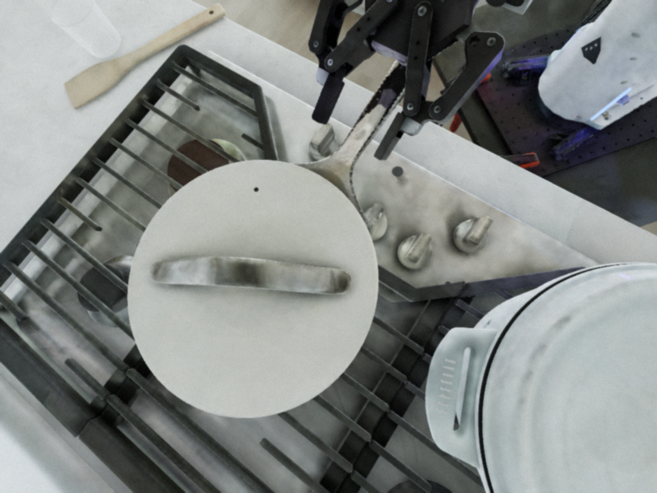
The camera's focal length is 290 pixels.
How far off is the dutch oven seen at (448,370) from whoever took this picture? 21.3 cm.
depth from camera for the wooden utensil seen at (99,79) 48.6 cm.
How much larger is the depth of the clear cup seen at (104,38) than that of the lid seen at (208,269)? 27.0 cm.
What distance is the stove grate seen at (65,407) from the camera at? 33.6 cm.
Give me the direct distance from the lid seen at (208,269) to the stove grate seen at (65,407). 30.6 cm.
